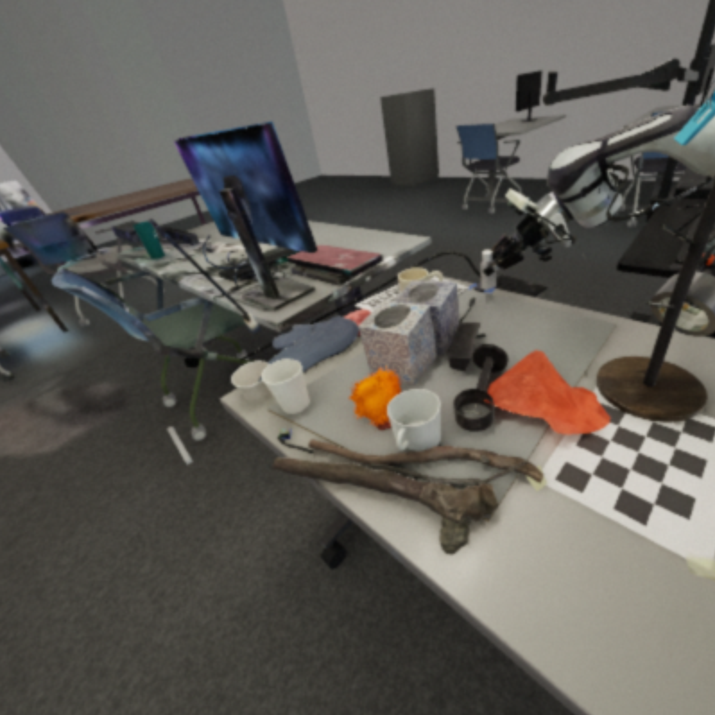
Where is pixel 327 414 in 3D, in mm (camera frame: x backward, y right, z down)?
(-755, -55, 116)

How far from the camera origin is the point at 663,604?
392 millimetres

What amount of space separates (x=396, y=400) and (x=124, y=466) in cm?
172.2

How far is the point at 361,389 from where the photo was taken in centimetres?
68.4

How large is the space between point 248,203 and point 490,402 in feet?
3.012

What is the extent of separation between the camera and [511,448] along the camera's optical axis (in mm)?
596

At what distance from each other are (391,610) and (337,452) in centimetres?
75.9

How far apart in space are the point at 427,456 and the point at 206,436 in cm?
158.1

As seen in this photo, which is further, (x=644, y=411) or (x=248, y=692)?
(x=248, y=692)

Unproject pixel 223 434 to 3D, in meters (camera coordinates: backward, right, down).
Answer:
(-1.904, -0.643, 0.382)

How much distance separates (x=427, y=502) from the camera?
1.725ft

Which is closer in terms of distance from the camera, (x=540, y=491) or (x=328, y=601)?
(x=540, y=491)

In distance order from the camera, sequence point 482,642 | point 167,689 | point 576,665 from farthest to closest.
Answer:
point 167,689
point 482,642
point 576,665

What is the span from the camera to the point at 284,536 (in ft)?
4.546

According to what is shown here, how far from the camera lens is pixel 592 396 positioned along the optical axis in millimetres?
646

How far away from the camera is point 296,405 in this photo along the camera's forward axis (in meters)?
0.762

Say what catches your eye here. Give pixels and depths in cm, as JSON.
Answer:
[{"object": "orange fluffy toy", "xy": [366, 400], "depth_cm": 67.0}, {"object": "orange-red crumpled sheet", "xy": [540, 379], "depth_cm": 68.0}, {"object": "monitor", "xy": [239, 201], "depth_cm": 107.9}, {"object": "stand", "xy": [626, 389], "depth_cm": 63.3}, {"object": "chair", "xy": [178, 325], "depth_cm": 180.9}]

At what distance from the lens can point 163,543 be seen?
1473 millimetres
